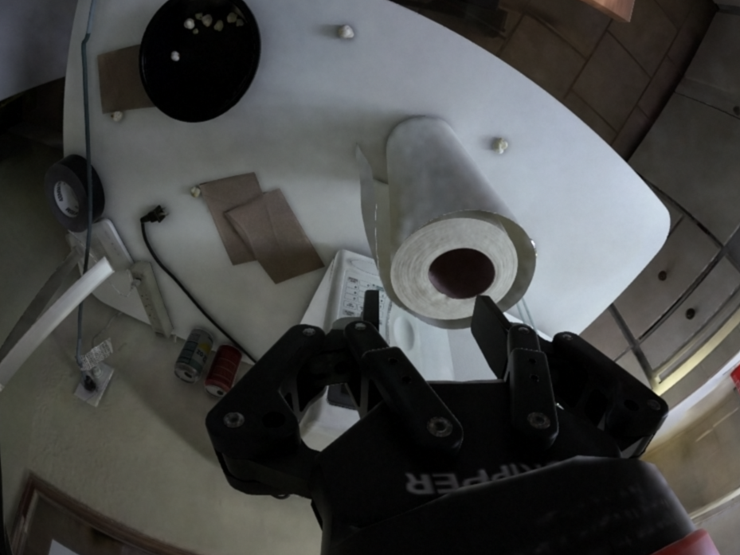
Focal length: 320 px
A straight line from pixel (698, 125) to the grey power cord at (87, 127) would be 172.7 centimetres long.
The range from the camera to the grey power cord at (87, 127) is 35.3 centimetres.
The black round dish at (220, 69) is at a depth of 34.7 centimetres.
The direct distance between the red soda can at (224, 374) and the white kitchen paper at (438, 232) works out to 64.4 centimetres.
